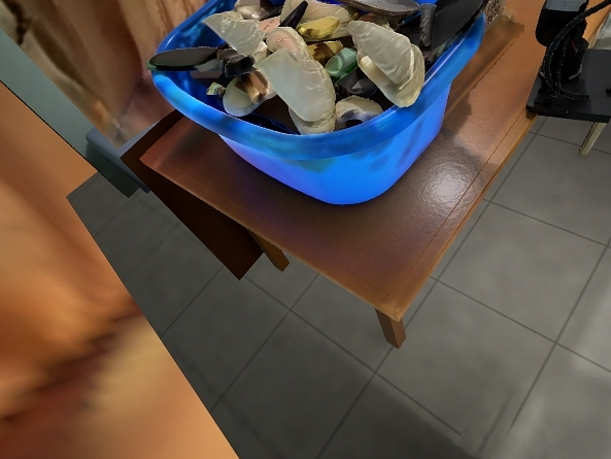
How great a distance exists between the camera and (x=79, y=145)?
1835 millimetres

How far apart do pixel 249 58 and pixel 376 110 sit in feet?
0.72

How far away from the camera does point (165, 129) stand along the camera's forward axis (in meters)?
1.03

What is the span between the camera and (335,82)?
0.63 metres

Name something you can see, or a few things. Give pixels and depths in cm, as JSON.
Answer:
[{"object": "blue plastic basket", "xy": [300, 163], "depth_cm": 63.1}]

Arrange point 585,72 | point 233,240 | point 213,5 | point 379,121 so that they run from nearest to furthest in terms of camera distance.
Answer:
point 379,121
point 585,72
point 213,5
point 233,240

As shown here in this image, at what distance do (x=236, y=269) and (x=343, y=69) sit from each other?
103.8cm

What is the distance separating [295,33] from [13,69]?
4.825ft

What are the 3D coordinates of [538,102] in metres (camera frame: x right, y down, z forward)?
(0.433, -0.237, 0.707)

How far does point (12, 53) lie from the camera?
1511mm

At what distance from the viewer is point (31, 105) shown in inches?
64.04

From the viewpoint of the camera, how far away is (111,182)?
6.647 feet

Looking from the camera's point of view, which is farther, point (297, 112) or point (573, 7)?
point (573, 7)

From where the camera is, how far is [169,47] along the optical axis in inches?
31.93

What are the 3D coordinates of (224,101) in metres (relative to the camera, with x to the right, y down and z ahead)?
(-0.142, -0.224, 0.667)

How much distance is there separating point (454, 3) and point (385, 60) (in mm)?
175

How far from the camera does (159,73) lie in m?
0.75

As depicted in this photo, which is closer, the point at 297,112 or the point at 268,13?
the point at 297,112
